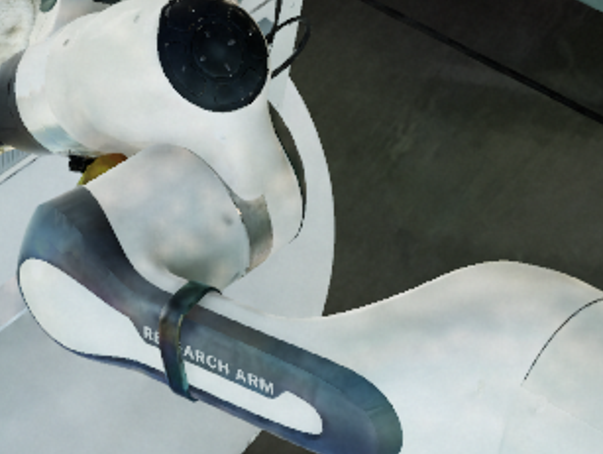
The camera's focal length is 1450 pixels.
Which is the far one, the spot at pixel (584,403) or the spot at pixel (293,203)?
spot at pixel (293,203)
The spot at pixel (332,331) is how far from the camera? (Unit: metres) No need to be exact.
0.72
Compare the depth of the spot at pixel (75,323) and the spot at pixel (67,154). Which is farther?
spot at pixel (67,154)
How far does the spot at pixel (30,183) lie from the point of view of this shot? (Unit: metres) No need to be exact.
1.42
